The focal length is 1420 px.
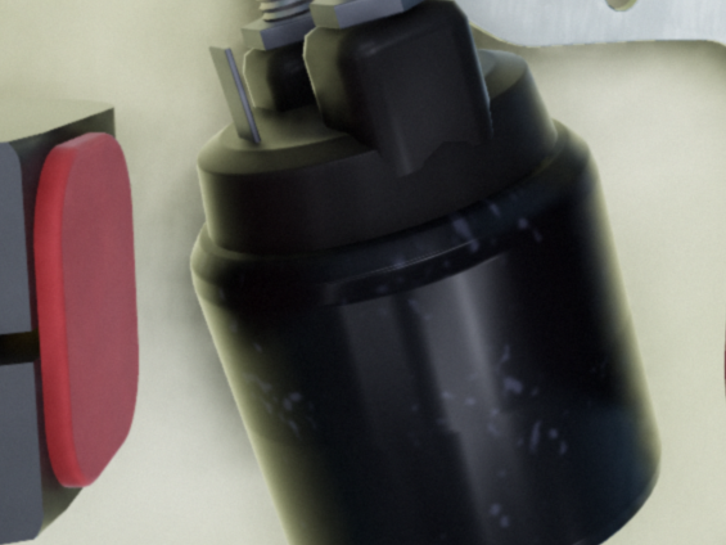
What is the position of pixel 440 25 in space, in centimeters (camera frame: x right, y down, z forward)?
(0.8, -2.6, 15.2)

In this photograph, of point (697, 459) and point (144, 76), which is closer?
point (144, 76)

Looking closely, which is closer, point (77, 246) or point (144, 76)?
point (77, 246)

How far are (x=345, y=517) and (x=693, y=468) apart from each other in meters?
0.09

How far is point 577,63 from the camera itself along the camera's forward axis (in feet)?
0.69

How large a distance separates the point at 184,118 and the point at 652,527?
10.5cm

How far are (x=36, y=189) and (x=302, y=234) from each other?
34 millimetres

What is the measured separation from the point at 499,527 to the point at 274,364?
3.2 cm

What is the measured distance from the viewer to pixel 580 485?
165 mm

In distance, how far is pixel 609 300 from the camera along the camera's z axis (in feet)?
0.55

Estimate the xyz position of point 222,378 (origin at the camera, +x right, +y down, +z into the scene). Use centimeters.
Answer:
(-2.0, 1.5, 20.3)

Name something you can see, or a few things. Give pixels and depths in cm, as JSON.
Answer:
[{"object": "black solenoid", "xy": [437, 165], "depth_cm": 15.4}]

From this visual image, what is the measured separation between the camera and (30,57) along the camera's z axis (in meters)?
0.18

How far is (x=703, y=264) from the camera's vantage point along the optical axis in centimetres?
22.6

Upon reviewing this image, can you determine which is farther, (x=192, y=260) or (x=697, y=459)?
(x=697, y=459)

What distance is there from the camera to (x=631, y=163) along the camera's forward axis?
217 millimetres

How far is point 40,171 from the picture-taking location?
0.13m

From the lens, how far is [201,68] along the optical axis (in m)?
0.19
